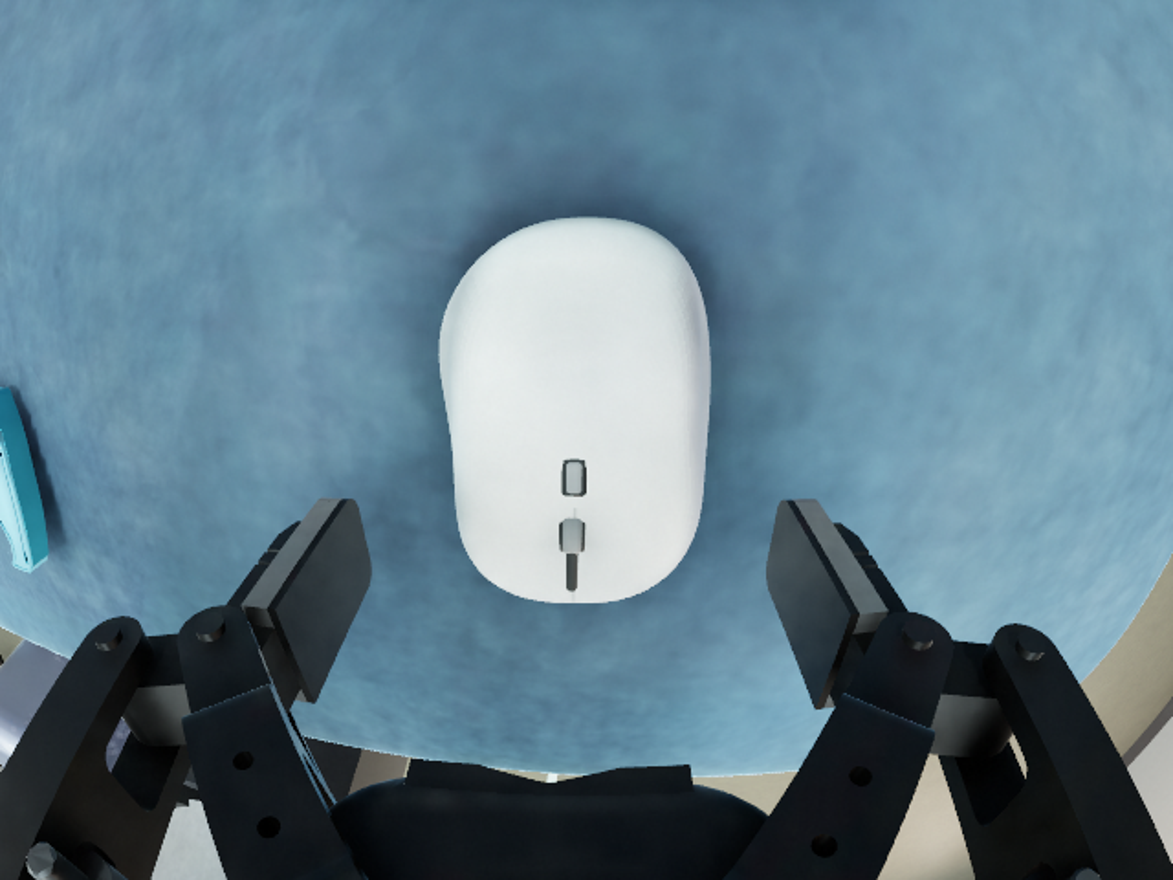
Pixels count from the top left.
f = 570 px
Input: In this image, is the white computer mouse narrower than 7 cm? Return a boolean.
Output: true
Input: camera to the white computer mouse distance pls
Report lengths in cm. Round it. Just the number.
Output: 10
